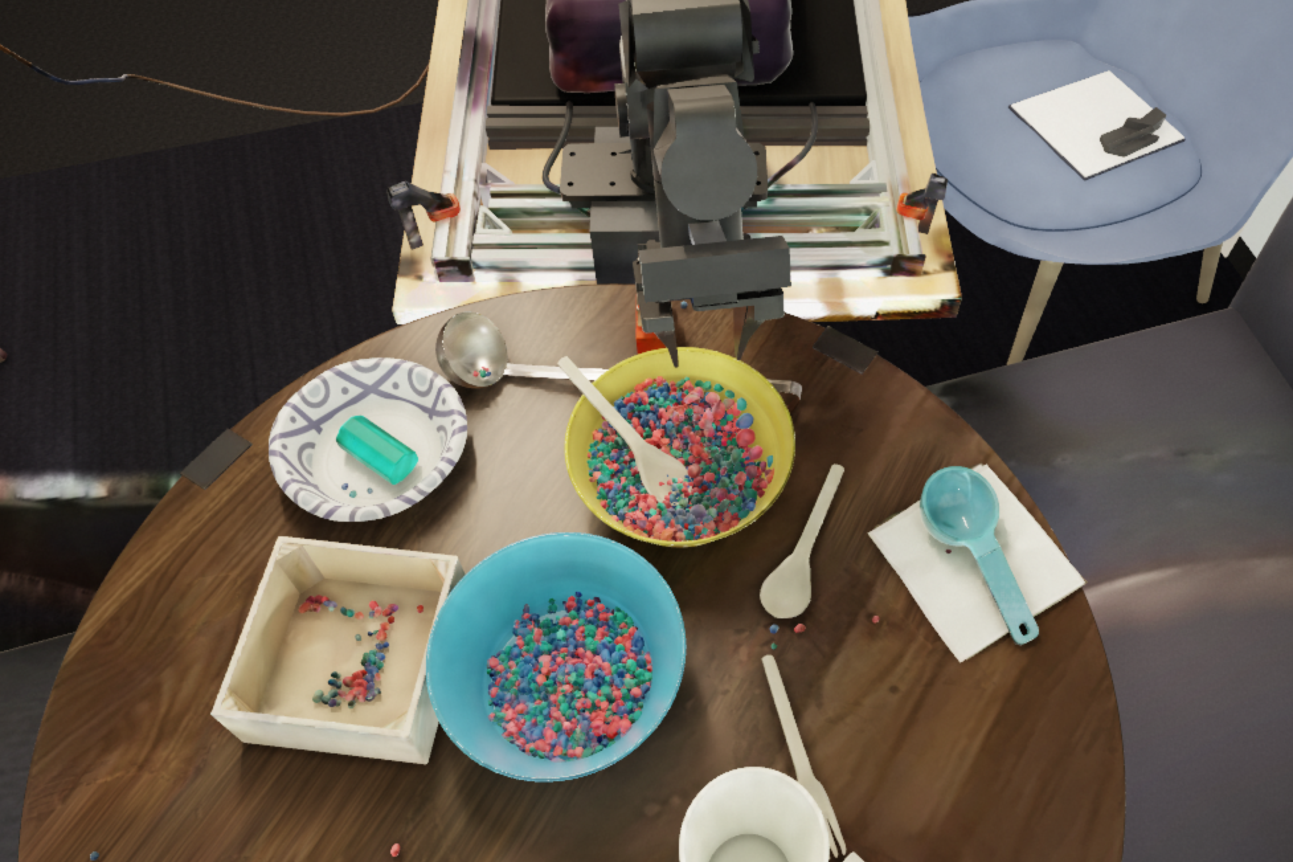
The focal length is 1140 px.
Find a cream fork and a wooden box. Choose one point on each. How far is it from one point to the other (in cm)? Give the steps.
Cream fork: pixel (802, 771), depth ≈ 79.0 cm
Wooden box: pixel (265, 695), depth ≈ 80.9 cm
Offset in the image plane ≈ 38.5 cm
Depth offset = 80.9 - 79.0 = 1.9 cm
Total distance = √(offset in the image plane² + depth offset²) = √(38.5² + 1.9²) = 38.5 cm
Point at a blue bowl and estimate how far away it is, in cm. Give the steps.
Location: (495, 589)
Edges: (426, 656), (685, 656)
Span in the image = 685 - 426 = 259 px
Physical span ≈ 17.5 cm
Distance from the camera = focal length · physical span / span in the image = 1140 · 17.5 / 259 = 77.0 cm
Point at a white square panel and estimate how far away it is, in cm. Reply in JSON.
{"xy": [1073, 126], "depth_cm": 219.9}
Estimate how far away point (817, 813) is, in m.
0.67
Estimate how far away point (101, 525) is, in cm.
200.6
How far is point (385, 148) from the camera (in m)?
2.54
